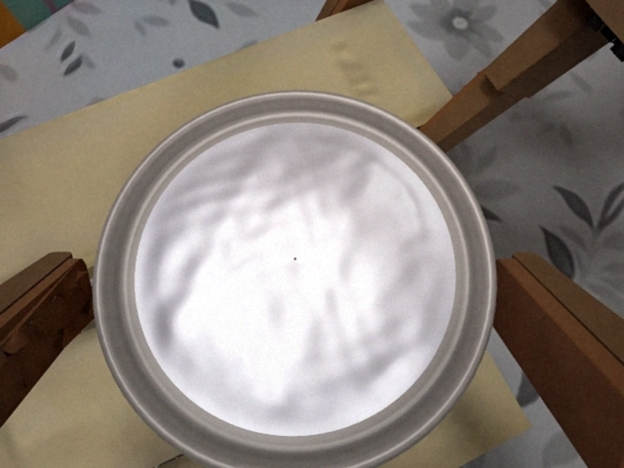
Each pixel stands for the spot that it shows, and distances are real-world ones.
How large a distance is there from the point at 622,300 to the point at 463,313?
0.759 ft

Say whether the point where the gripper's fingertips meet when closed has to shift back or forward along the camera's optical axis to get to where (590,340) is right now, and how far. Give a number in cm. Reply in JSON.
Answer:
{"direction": "back", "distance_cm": 2.4}

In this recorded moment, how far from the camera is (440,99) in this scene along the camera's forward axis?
125 millimetres

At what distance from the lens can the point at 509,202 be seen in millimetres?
249

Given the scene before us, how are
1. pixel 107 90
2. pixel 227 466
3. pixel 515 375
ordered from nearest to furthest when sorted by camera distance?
pixel 227 466 < pixel 515 375 < pixel 107 90

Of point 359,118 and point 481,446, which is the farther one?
point 481,446

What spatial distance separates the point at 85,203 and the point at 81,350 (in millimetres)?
58

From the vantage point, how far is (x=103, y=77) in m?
0.281

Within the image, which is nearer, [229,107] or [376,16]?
[229,107]

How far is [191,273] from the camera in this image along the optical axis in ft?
0.203

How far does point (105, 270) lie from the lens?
61mm

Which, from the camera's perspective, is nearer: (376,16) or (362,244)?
(362,244)

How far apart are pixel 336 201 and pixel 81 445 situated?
0.127 m

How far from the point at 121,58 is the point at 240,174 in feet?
0.908

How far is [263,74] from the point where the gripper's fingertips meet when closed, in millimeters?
83

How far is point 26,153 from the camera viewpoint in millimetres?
120

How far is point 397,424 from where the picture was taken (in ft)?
0.181

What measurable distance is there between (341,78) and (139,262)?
0.093 m

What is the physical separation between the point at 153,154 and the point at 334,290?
0.037 m

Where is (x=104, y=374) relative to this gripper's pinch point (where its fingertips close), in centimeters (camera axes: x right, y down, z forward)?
(-6.8, 3.9, 6.4)

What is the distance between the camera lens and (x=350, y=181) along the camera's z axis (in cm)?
6.7

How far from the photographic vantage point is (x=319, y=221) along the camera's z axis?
0.064 metres

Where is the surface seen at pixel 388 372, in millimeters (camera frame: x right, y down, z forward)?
(11, 20, 58)

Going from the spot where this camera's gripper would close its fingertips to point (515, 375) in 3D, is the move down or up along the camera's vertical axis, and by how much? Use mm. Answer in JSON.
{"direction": "down", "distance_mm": 67}

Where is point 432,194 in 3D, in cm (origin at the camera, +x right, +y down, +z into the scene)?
(2.0, -0.7, 6.7)

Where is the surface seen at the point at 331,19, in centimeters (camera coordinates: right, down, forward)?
(0.7, -7.3, 13.6)

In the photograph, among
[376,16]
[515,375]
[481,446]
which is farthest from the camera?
[515,375]
